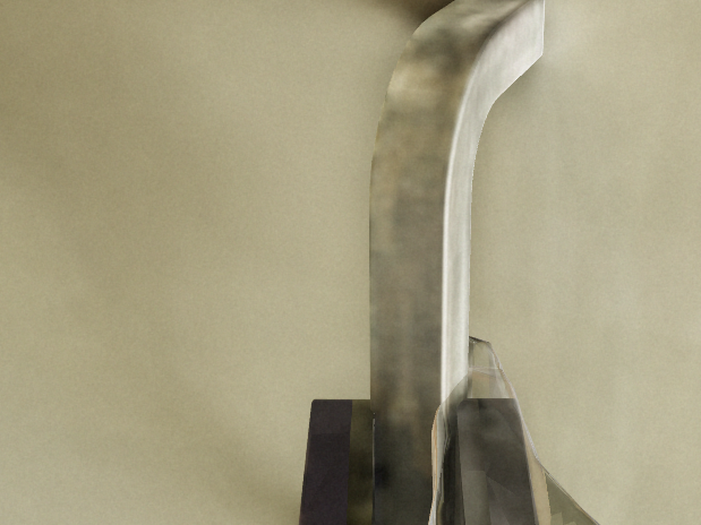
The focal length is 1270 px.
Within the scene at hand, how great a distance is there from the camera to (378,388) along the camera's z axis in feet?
0.443

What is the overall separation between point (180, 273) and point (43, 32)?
0.127 feet

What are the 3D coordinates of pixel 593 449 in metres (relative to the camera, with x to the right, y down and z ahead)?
(0.031, 0.024, 0.163)

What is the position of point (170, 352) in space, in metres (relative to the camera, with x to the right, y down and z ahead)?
(-0.027, 0.013, 0.188)

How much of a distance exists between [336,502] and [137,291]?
75 mm

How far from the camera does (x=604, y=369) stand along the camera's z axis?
0.158 meters

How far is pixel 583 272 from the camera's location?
0.154m

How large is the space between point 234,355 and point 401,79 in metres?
0.068

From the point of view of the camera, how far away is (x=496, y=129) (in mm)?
152

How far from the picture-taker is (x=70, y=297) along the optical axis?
0.193 meters

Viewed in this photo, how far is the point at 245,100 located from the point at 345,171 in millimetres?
17

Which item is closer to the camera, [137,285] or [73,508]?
[137,285]

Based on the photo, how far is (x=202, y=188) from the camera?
0.175m

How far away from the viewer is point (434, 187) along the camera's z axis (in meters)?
0.124

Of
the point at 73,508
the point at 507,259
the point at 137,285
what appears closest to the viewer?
the point at 507,259

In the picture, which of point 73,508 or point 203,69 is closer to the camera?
point 203,69

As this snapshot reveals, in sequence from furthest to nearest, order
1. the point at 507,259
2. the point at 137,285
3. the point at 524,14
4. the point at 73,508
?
the point at 73,508, the point at 137,285, the point at 507,259, the point at 524,14

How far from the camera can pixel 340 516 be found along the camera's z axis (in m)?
0.119

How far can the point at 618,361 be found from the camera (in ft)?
0.514

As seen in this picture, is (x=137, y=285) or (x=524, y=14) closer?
(x=524, y=14)

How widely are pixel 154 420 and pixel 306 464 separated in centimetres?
7.2

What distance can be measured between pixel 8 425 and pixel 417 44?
0.113 metres

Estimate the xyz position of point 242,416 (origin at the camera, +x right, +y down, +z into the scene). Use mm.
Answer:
(-16, 23, 187)
